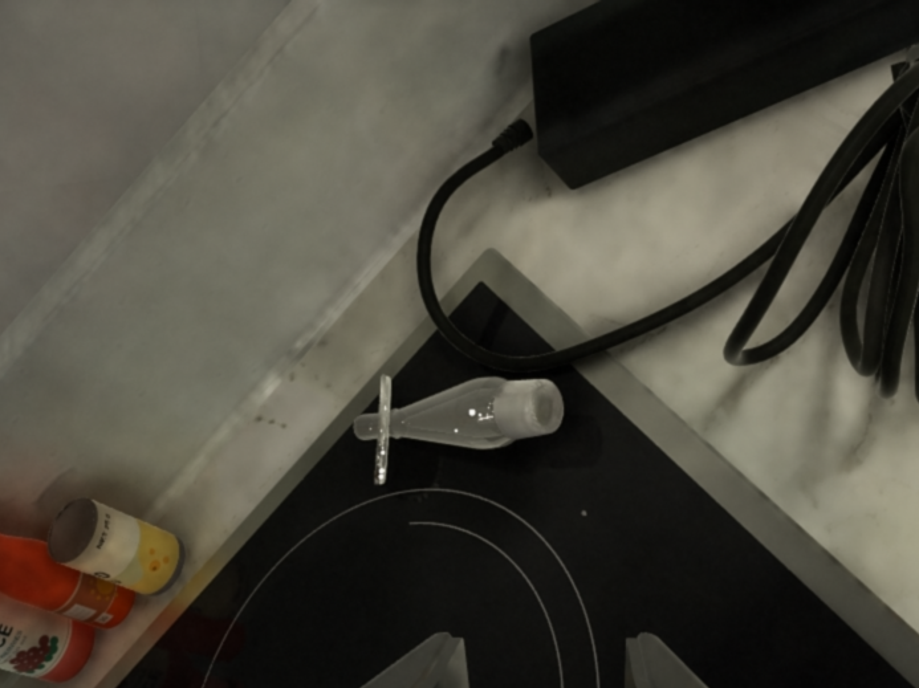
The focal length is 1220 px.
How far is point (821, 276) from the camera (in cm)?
41.7
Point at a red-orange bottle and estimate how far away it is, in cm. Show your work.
Pixel: (3, 554)
Opposite edges: (28, 605), (47, 546)
Apparent size = √((47 − 28)² + (605 − 546)²) = 62 px
Actual size ≈ 2.5 cm
Depth = focal length × actual size / apparent size = 1220 × 2.5 / 62 = 49.2 cm
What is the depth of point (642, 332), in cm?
43.6
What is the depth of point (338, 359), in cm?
52.2
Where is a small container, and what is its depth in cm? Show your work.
Pixel: (143, 550)
Opposite edges: (53, 523), (181, 570)
Apparent size = √((181 − 53)² + (570 − 523)²) = 136 px
Actual size ≈ 5.4 cm
Depth = focal length × actual size / apparent size = 1220 × 5.4 / 136 = 48.4 cm
